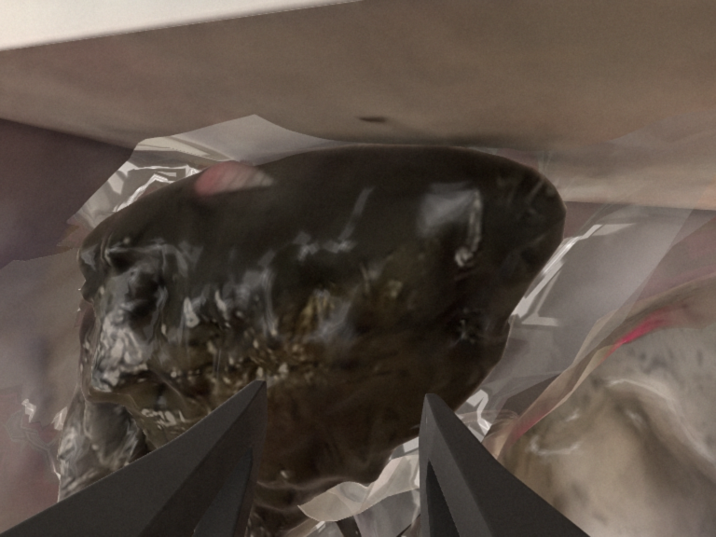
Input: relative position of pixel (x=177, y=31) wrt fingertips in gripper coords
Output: left by 0.036 m, up by 0.080 m and forward by 0.023 m
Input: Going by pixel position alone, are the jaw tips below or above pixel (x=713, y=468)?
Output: above
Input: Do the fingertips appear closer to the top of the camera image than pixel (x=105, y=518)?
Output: yes
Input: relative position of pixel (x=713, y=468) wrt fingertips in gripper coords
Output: right by 0.119 m, down by 0.049 m and forward by 0.031 m
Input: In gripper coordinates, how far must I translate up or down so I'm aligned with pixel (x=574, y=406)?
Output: down by 0.051 m
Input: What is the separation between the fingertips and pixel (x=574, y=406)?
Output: 0.116 m
